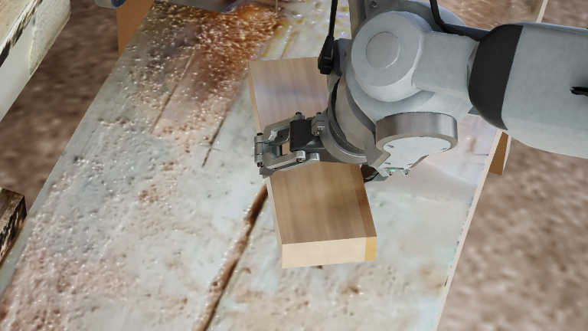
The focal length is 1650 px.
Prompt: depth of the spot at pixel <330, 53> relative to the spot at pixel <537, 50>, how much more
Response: 26 cm

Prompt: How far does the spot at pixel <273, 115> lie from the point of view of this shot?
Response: 149 cm

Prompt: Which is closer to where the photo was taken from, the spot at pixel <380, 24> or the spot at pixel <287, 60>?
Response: the spot at pixel <380, 24>

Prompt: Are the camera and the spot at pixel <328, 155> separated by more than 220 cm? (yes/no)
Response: no

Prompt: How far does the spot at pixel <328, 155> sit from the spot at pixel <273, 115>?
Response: 15 cm

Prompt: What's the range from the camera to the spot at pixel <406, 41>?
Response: 113 cm

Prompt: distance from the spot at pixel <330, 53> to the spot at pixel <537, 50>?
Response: 29 cm

